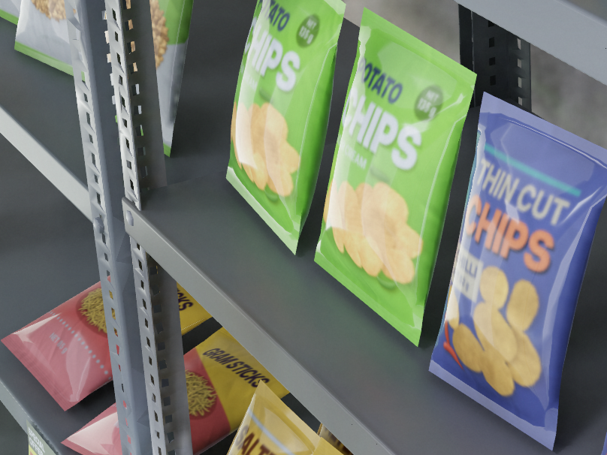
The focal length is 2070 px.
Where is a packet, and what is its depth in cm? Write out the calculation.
Position in the image: (403, 138)
Edge pixels: (366, 304), (420, 40)
Apparent span = √((420 - 366)² + (304 - 40)²) = 269 px
True span ≈ 20.3 cm
Distance from the camera = focal length · true span / apparent span = 2070 · 20.3 / 269 = 156.2 cm
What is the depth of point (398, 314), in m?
1.499
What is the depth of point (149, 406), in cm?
182.0
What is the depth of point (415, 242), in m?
1.461
